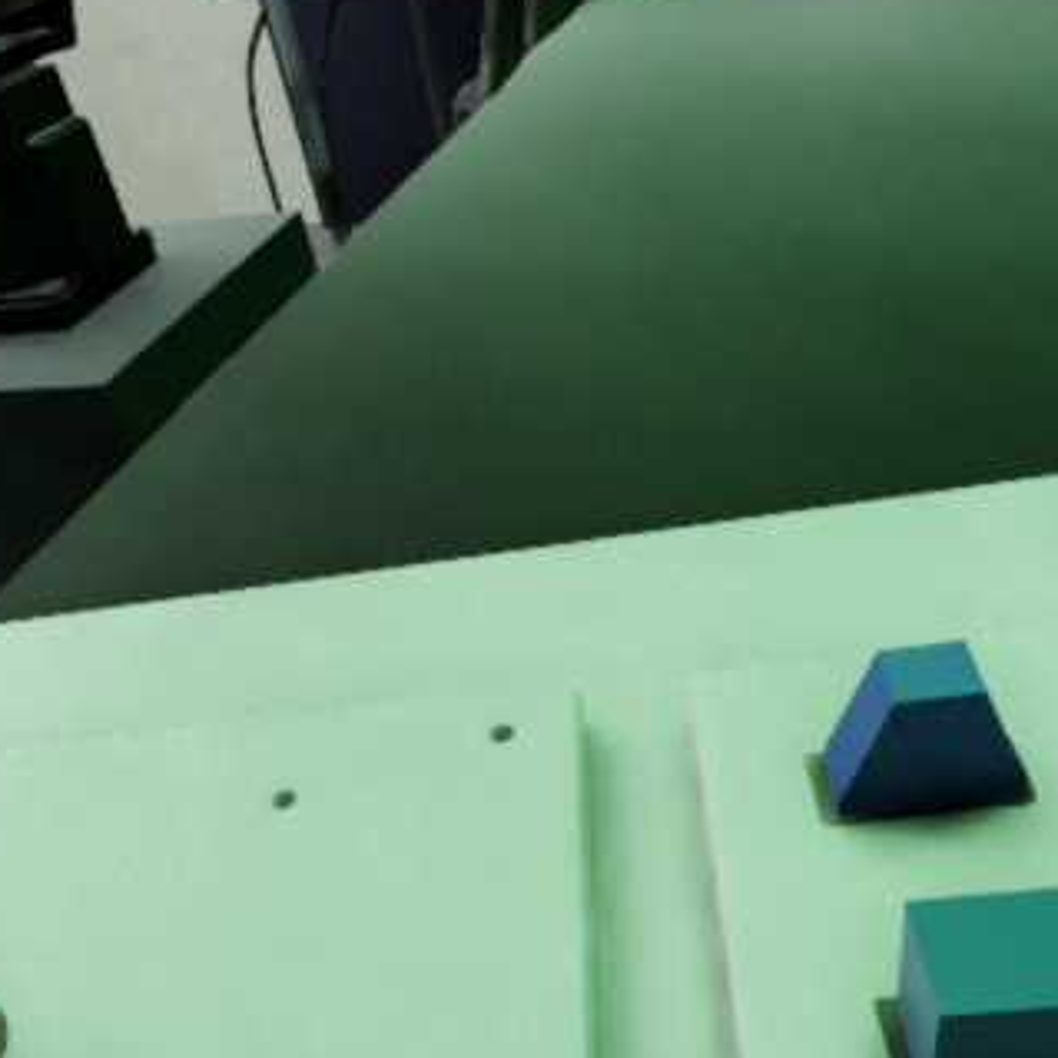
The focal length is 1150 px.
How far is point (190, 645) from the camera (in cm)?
20.0
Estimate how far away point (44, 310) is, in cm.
35.8
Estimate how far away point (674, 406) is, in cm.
25.0
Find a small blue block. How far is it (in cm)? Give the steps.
Location: (920, 694)
Edges: (832, 735), (997, 717)
Apparent size = sqrt((997 - 832)^2 + (735 - 717)^2) = 166 px
Real size ≈ 1.9 cm
Distance from the camera = focal length * real size / apparent size = 1150 * 1.9 / 166 = 13.2 cm
